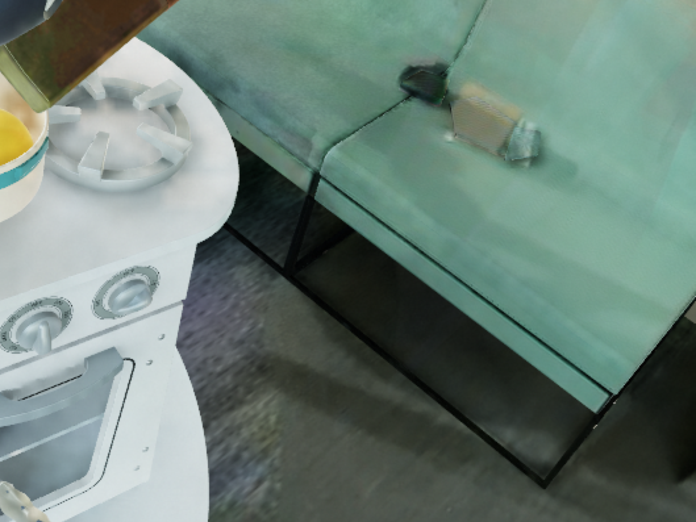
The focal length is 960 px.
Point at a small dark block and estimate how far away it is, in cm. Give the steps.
Location: (436, 91)
Edge pixels: (406, 78), (444, 93)
Span in the image = sqrt((444 - 406)^2 + (93 - 78)^2) = 41 px
Actual span: about 9.5 cm
Depth = focal length * actual span / span in the image = 960 * 9.5 / 41 = 222.4 cm
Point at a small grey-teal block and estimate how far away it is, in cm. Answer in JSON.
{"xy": [528, 141], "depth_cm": 218.8}
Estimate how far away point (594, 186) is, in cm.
214.4
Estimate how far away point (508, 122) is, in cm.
223.7
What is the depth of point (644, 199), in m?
2.123
